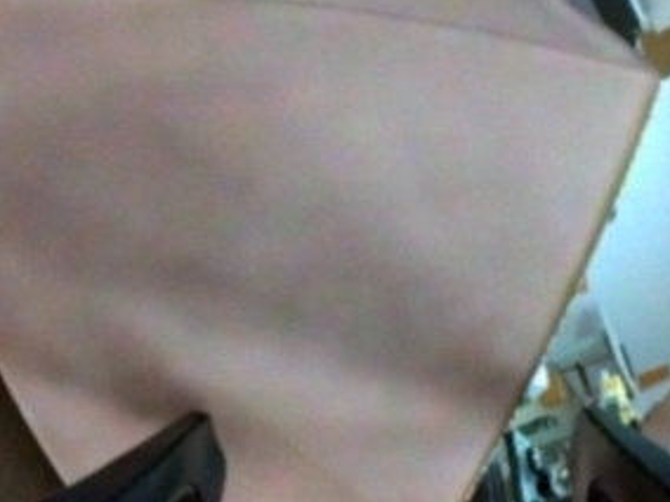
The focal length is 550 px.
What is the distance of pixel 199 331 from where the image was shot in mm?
83

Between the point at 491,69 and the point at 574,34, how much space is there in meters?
0.01

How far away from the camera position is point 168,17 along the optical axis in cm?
5.4

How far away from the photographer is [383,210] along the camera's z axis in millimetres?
66

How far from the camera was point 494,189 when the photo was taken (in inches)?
2.45

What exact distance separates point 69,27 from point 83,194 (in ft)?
0.07

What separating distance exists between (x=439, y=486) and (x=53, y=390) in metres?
0.08

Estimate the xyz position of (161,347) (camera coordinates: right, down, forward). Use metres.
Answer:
(-0.028, 0.016, 0.086)

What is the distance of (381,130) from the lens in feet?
0.20

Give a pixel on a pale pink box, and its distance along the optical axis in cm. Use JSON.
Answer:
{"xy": [347, 140], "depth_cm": 6.1}

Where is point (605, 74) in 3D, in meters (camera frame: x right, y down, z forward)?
(0.028, -0.019, 0.052)

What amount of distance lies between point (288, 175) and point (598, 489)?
0.07 meters

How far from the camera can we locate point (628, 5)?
161 mm

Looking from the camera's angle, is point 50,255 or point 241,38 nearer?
point 241,38

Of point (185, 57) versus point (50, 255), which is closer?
point (185, 57)

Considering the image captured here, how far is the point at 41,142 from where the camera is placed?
6.5 centimetres

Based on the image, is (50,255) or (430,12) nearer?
(430,12)

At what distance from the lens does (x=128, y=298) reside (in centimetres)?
8.0
